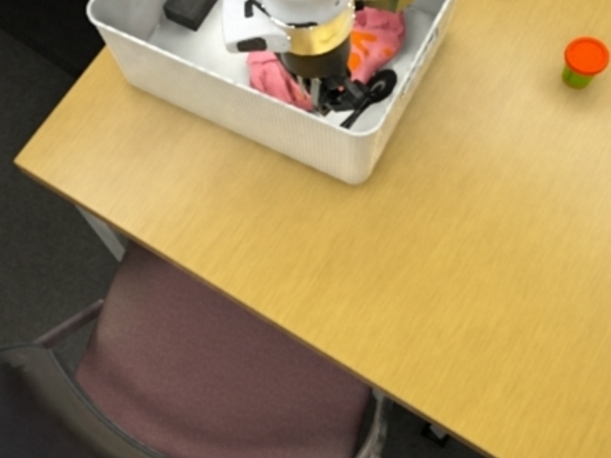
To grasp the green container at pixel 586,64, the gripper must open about 6.5 cm.
